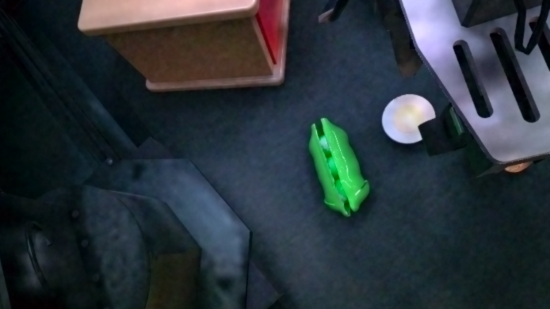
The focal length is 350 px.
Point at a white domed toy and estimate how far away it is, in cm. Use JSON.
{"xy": [405, 130], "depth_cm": 28.0}
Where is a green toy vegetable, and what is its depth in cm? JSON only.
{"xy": [324, 160], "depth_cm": 28.7}
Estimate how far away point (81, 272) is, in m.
0.22
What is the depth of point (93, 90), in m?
0.41
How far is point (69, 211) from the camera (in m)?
0.24
